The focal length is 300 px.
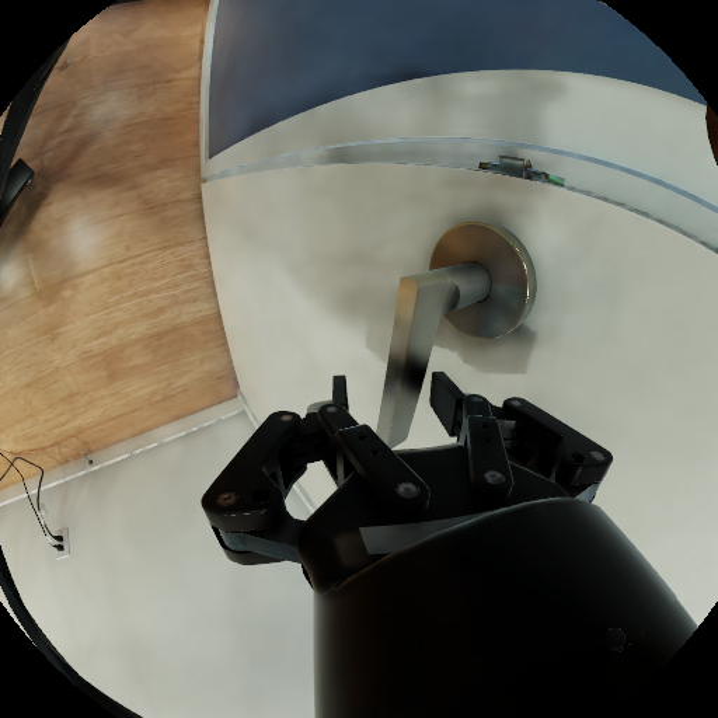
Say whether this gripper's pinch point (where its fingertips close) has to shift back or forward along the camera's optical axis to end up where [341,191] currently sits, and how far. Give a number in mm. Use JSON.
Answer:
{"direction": "forward", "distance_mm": 54}

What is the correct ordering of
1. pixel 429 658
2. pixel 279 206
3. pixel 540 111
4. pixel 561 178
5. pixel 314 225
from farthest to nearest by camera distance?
1. pixel 279 206
2. pixel 314 225
3. pixel 561 178
4. pixel 540 111
5. pixel 429 658

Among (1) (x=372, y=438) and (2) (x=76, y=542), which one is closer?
(1) (x=372, y=438)

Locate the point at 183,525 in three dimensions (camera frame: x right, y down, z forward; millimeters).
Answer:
(-552, 522, 721)

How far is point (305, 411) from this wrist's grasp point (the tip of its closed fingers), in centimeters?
36.9

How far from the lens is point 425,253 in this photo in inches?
7.24

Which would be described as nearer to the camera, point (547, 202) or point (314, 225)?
point (547, 202)

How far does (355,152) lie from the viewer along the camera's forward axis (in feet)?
0.744

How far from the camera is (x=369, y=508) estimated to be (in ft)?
0.240

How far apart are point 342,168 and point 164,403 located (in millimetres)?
1135

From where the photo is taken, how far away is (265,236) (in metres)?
0.397

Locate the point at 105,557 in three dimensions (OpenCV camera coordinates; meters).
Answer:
(-0.800, 0.627, 0.545)

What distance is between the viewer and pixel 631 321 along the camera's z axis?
9.4 cm

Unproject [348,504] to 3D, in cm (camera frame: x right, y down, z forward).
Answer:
(-0.3, 4.0, 7.5)

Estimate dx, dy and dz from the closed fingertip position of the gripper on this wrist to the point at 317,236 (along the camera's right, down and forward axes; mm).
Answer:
(-59, -141, 110)

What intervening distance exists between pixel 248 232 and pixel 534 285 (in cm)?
46.2

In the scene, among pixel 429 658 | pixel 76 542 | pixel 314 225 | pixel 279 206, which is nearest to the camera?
pixel 429 658

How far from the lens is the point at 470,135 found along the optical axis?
128mm

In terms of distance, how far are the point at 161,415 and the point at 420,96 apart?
1271 millimetres

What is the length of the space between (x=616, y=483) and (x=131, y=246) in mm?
1094

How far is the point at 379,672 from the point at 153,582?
99.2 cm

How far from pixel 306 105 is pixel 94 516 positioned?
49.93 inches

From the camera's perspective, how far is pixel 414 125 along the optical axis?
152mm

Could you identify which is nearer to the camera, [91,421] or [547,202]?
[547,202]

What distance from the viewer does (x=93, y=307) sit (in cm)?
67.1

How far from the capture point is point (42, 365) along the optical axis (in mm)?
597

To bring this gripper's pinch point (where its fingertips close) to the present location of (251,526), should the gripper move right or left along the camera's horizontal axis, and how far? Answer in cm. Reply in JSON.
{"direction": "left", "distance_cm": 4.7}
